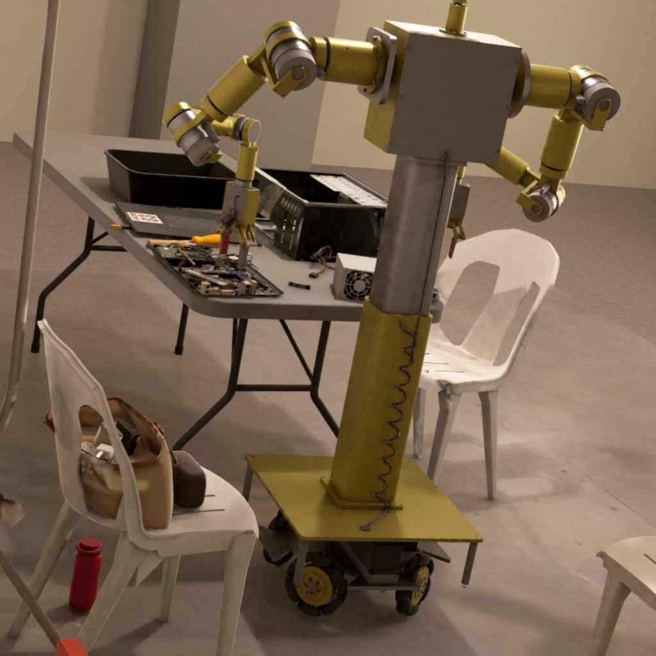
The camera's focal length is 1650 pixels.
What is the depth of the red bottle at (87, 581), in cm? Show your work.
Actual size ~ 6.6 cm
Opposite edges: (71, 580), (98, 583)
Size in the image = sqrt((98 - 71)**2 + (583 - 580)**2) = 27 px
Depth = focal length * actual size / size in the image = 1650 * 6.6 / 27 = 403.3 cm
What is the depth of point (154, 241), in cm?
460.2
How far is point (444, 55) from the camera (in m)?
3.90
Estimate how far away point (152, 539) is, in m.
3.55
